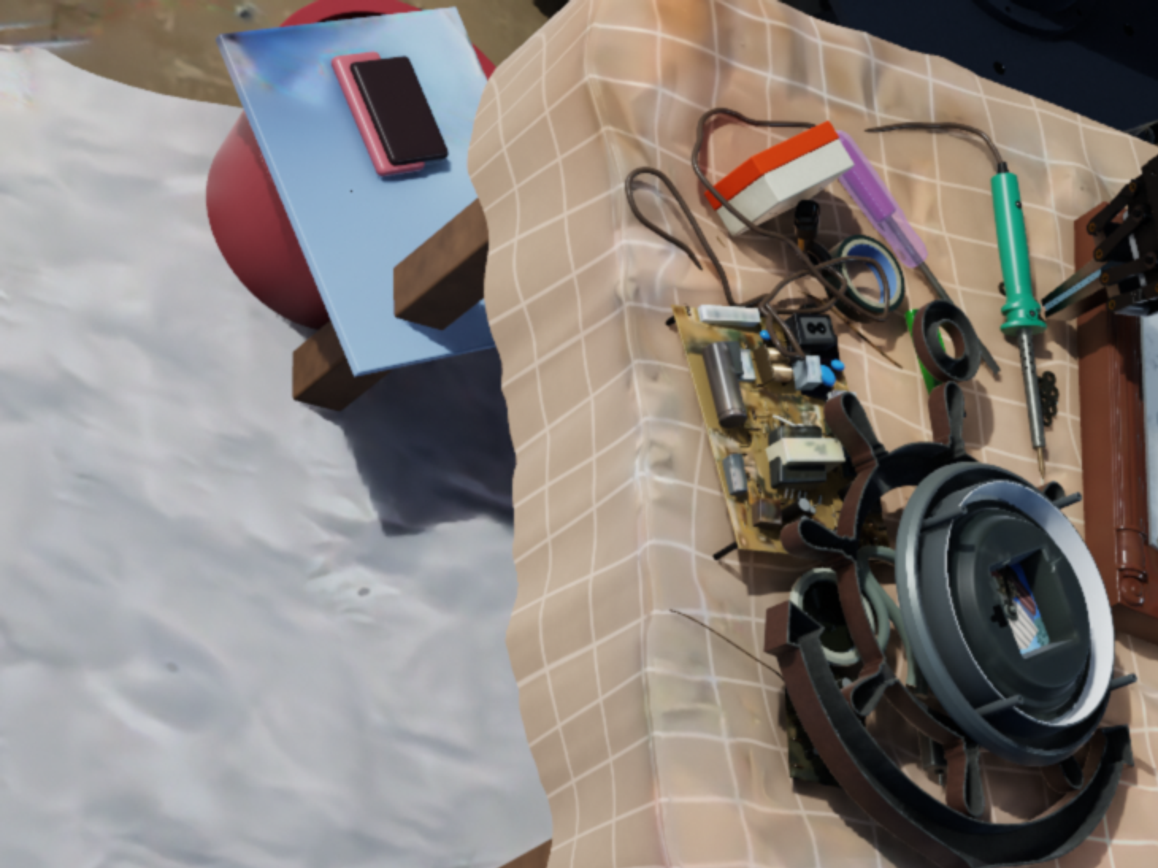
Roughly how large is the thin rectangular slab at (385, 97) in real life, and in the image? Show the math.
Real span ≈ 10.0 cm
Edges: (366, 52), (416, 171)
Span in the image = √((416 - 366)² + (171 - 52)²) = 129 px
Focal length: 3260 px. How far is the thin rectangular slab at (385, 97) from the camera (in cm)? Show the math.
Depth = focal length × real span / span in the image = 3260 × 10.0 / 129 = 252.7 cm
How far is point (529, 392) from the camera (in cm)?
213.6
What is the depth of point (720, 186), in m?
2.112
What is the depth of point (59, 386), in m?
2.404
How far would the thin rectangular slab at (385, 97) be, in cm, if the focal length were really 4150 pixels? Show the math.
Depth = focal length × real span / span in the image = 4150 × 10.0 / 129 = 321.7 cm
